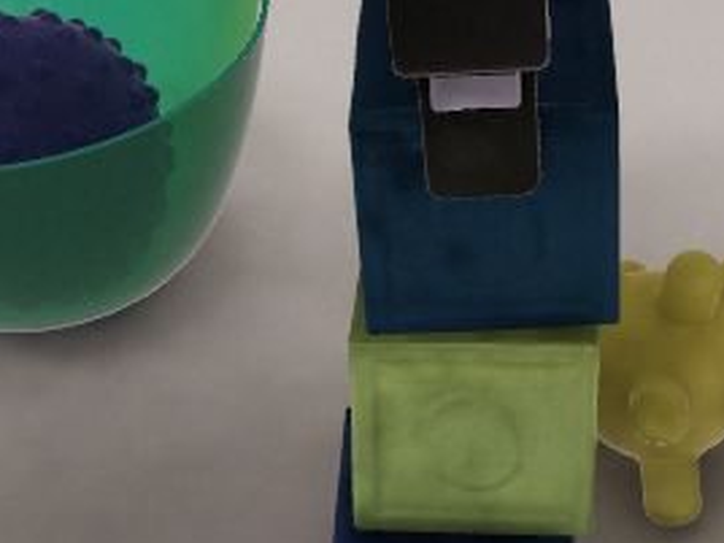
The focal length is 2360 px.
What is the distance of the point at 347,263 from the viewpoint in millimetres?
703

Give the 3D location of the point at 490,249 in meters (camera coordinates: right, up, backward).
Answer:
(0.026, 0.004, -0.487)

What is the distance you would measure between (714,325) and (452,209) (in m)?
0.128

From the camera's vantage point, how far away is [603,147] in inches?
18.55

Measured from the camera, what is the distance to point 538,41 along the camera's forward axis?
1.325 feet

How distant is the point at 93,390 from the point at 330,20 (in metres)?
0.199

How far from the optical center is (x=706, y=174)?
72.3 cm

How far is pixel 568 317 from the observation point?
19.60 inches

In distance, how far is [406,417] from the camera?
20.23 inches

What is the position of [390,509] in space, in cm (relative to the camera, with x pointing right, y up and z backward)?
(0.6, -5.3, -53.0)

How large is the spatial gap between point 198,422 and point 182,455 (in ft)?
0.044

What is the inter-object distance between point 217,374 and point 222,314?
0.027 m

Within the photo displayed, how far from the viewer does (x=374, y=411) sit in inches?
20.19

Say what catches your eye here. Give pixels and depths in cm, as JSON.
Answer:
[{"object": "yellow microbe shaped toy", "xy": [652, 390], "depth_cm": 57.0}, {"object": "light green block", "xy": [484, 422], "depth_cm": 51.1}]

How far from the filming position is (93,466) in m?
0.642
